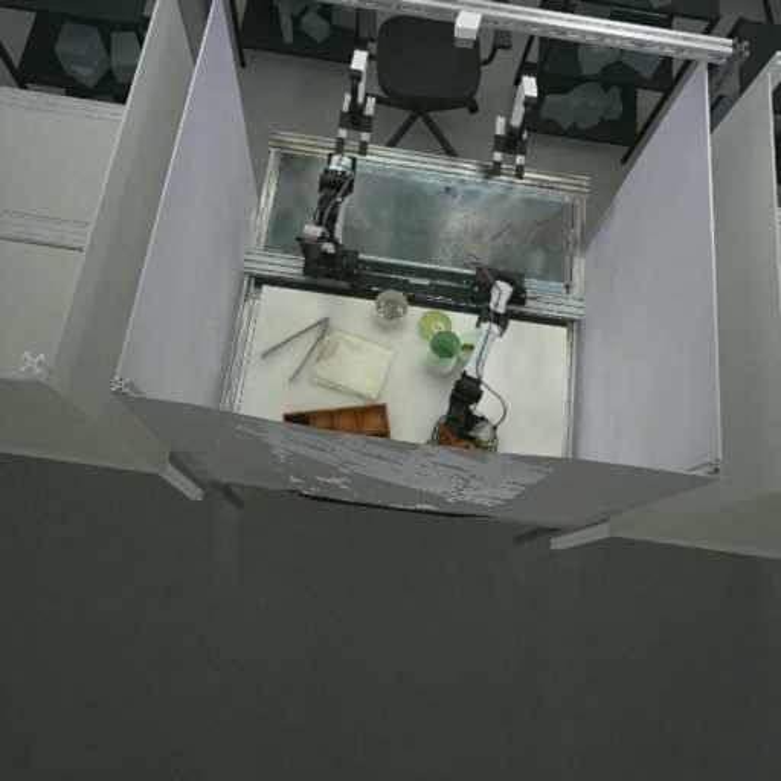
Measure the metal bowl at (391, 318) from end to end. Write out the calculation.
Real span ≈ 11.8 cm
Edge pixels: (375, 306), (407, 312)
Apparent span = √((407 - 375)² + (312 - 306)²) = 33 px
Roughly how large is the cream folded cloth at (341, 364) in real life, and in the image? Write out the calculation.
Real span ≈ 25.0 cm
Edge pixels: (317, 356), (385, 379)
Apparent span = √((385 - 317)² + (379 - 356)²) = 72 px
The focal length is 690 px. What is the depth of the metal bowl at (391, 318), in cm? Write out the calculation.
Depth = focal length × real span / apparent span = 690 × 11.8 / 33 = 246.7 cm
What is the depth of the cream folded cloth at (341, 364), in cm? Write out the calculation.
Depth = focal length × real span / apparent span = 690 × 25.0 / 72 = 239.6 cm
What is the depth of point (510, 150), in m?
2.710
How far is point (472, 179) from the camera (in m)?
2.666
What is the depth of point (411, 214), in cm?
259.5
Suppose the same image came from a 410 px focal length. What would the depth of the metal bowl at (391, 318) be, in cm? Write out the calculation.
Depth = focal length × real span / apparent span = 410 × 11.8 / 33 = 146.6 cm
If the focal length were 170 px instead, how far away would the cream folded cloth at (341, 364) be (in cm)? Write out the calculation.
Depth = focal length × real span / apparent span = 170 × 25.0 / 72 = 59.0 cm
